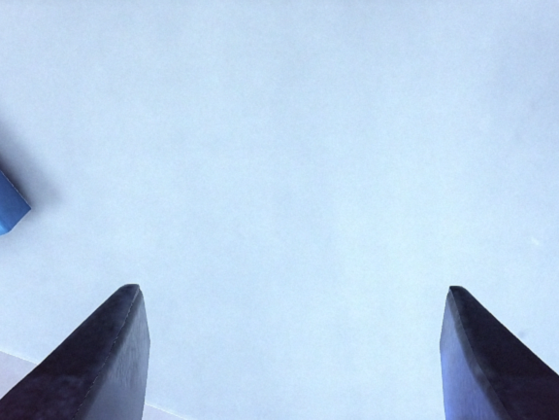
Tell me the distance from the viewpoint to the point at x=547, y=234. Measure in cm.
16.8 cm.

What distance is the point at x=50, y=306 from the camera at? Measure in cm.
18.2 cm.

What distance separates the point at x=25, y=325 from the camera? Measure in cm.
18.5 cm.

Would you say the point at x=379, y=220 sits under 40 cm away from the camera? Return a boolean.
True

